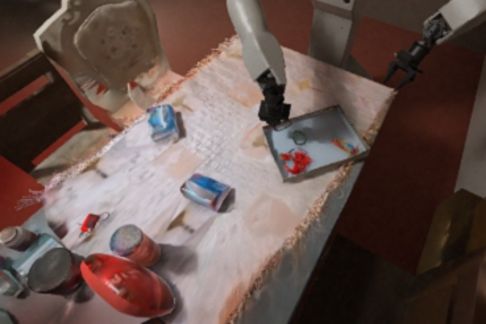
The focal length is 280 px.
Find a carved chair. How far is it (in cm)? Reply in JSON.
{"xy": [136, 65], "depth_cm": 150.8}
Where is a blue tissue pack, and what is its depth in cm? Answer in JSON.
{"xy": [160, 116], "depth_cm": 105.7}
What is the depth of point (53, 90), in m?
1.237
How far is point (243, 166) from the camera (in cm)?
100.1
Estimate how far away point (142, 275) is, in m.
0.707
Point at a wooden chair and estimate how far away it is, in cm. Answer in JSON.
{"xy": [38, 133], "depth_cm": 126.3}
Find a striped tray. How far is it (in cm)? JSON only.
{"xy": [332, 127], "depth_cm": 110.1}
